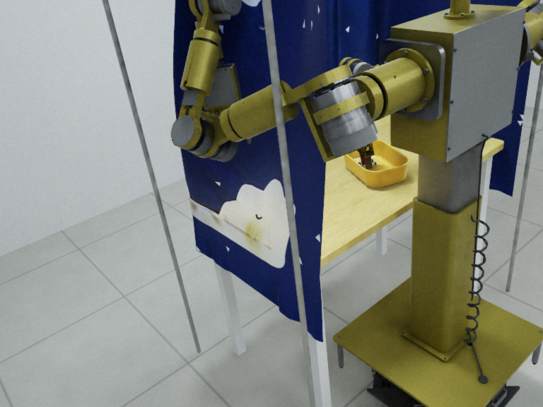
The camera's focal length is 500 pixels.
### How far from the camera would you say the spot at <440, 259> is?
1.4 m.

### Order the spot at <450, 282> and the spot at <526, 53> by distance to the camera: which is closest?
The spot at <526, 53>.

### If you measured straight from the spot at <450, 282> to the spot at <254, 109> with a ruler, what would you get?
0.8 m.

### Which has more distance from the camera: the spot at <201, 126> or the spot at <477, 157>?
The spot at <477, 157>.

